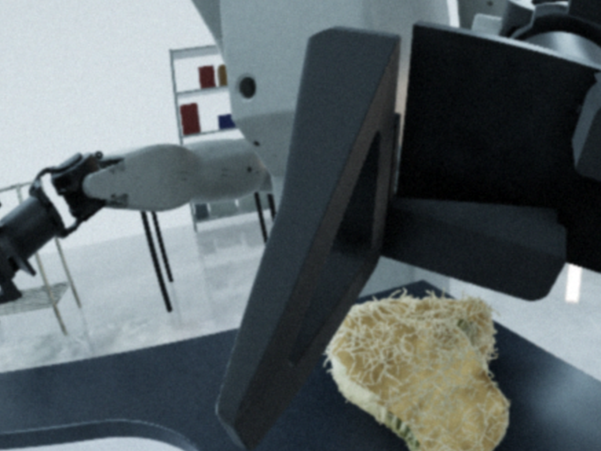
**Question:** Compute the depth of the surface at (98, 189) in camera coordinates.
A) 8.6 inches
B) 17.4 inches
C) 2.1 inches
D) 4.3 inches
**Answer:** B

**Question:** How do the surface at (62, 381) and the surface at (300, 37) compare, which is closer to the camera?
A) the surface at (62, 381)
B) the surface at (300, 37)
**Answer:** A

**Question:** Which object has the greater depth, the surface at (10, 448) or the surface at (277, 220)?
A) the surface at (277, 220)
B) the surface at (10, 448)
**Answer:** B

**Question:** What's the distance between the surface at (98, 189) and the surface at (300, 37)?
A) 1.1 inches
B) 11.1 inches
C) 5.2 inches
D) 2.4 inches
**Answer:** B

